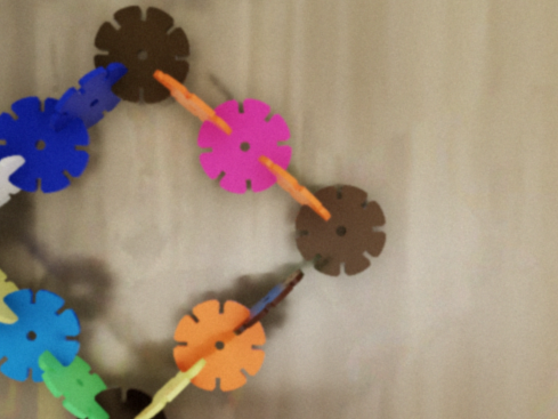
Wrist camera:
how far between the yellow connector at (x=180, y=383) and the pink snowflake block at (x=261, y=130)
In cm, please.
8.9 cm.
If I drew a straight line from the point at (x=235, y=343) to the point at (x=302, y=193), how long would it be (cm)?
5.8 cm.
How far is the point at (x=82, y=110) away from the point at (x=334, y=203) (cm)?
9.1 cm.
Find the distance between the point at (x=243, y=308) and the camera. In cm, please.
17.9 cm.
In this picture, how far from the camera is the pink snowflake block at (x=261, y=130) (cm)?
18.2 cm.
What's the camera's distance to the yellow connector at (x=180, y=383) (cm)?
16.4 cm.
